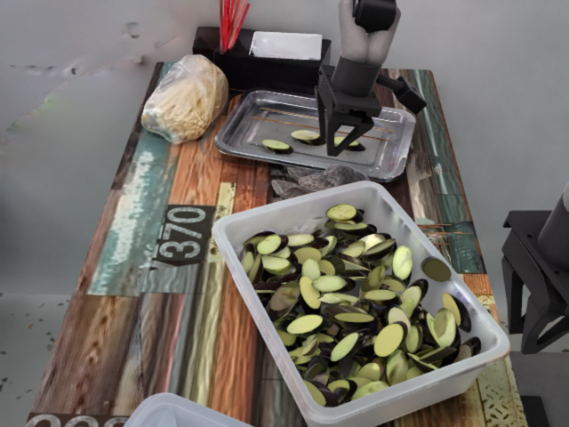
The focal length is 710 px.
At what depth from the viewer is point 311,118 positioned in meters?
1.24

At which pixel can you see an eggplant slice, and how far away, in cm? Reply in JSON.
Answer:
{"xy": [388, 336], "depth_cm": 78.8}

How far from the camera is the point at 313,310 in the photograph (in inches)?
33.35

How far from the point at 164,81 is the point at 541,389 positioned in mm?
957

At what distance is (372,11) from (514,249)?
1.481 feet

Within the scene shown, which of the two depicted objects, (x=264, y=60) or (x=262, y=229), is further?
(x=264, y=60)

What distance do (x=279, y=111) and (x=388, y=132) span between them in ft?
0.64

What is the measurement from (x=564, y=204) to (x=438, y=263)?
33.1 cm

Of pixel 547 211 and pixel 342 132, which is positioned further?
pixel 342 132

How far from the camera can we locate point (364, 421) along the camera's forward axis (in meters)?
0.75

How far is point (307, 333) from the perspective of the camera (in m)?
0.80

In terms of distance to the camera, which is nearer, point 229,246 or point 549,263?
point 549,263

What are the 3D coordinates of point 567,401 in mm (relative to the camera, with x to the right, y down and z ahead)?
(565, 375, 1414)

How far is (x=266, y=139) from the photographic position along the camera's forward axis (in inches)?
46.62

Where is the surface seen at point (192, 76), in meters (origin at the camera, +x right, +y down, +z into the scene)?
(-0.156, -0.231, 1.202)

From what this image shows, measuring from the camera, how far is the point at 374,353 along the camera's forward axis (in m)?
0.80

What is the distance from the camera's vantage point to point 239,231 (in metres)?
0.90

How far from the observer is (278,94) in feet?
4.17
